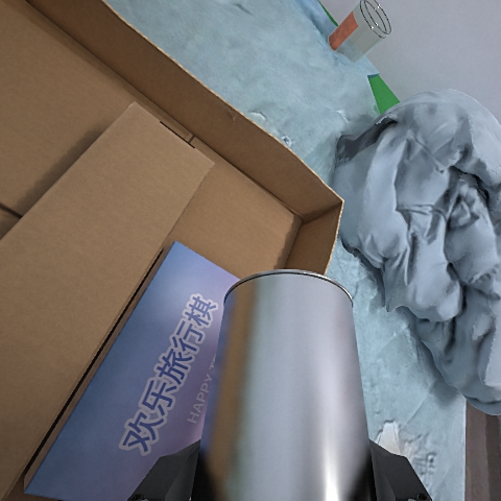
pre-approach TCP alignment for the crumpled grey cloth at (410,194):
Right 167 millimetres and up 213 millimetres.
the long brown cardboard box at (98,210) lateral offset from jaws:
Left 130 millimetres.
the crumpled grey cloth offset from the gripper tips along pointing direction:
256 millimetres.
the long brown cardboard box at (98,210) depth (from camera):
219 millimetres.
